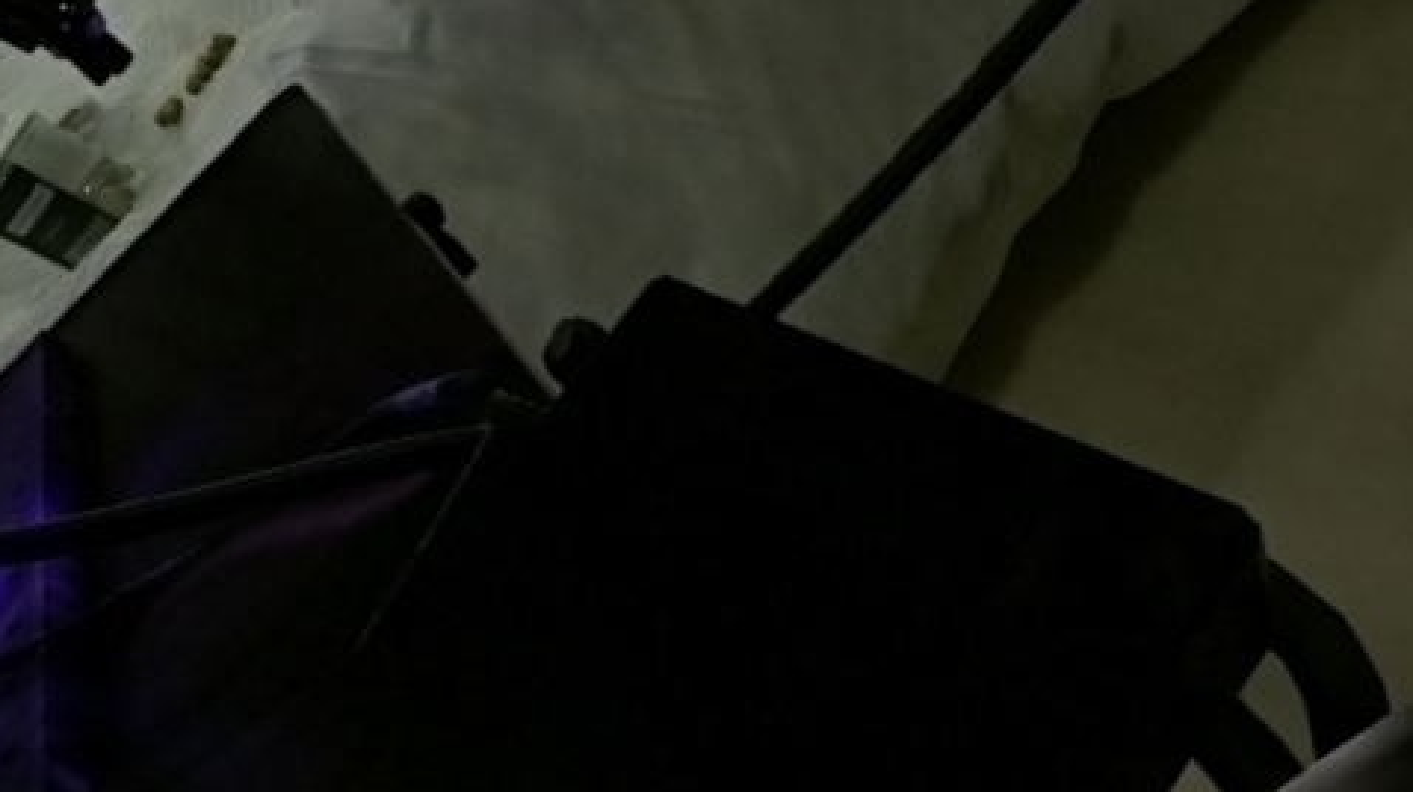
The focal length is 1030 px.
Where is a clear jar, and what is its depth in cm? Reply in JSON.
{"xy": [16, 187], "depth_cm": 68.1}
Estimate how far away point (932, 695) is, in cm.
10.3
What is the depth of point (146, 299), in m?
0.404
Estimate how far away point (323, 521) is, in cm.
24.7
